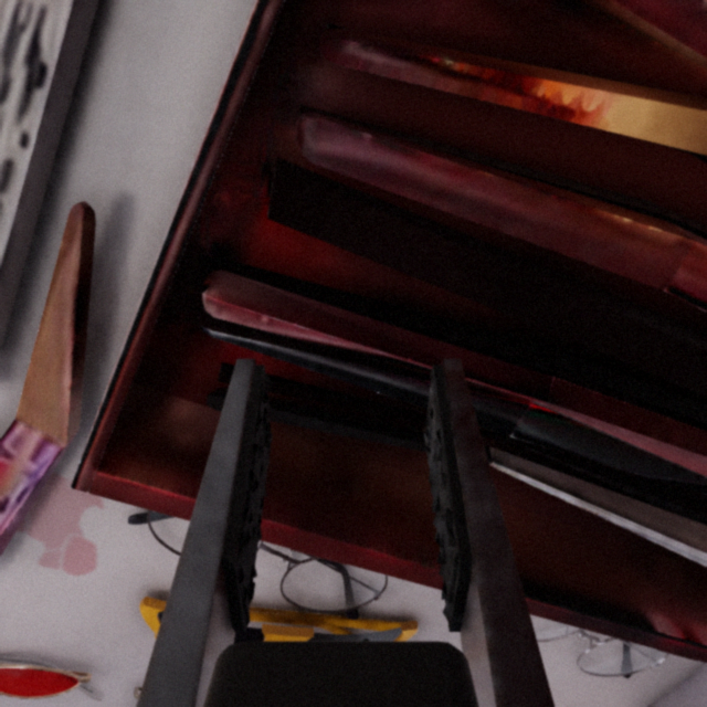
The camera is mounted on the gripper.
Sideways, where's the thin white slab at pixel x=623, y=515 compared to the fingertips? For the thin white slab at pixel x=623, y=515: 121 mm to the right.
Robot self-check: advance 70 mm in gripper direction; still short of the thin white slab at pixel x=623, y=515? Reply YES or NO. YES.
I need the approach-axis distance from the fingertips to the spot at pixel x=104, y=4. 122 mm or so.
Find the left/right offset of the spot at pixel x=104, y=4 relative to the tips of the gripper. 77 mm to the left to line up with the spot at pixel x=104, y=4.
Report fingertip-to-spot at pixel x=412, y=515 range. approx 156 mm
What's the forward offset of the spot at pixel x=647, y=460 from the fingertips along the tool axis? 97 mm from the fingertips.
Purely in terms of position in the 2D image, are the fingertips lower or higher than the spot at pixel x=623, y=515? The fingertips are higher in the 2D image.
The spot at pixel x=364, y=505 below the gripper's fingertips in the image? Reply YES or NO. YES.
